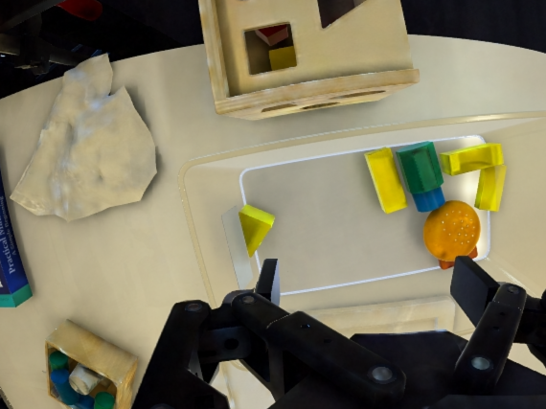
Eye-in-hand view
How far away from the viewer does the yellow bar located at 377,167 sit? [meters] 0.342 m
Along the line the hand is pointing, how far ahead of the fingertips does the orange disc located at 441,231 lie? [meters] 0.168 m
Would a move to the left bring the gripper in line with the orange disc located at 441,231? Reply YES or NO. NO
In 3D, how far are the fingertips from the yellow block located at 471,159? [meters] 0.233 m
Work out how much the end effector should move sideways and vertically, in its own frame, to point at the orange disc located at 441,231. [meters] right by 0.113 m / down by 0.040 m
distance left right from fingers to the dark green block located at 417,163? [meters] right by 0.080 m
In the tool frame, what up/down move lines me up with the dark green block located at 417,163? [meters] up by 0.032 m
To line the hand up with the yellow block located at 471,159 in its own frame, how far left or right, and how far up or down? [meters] right by 0.146 m / up by 0.037 m
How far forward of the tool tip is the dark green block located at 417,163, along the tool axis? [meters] 0.167 m
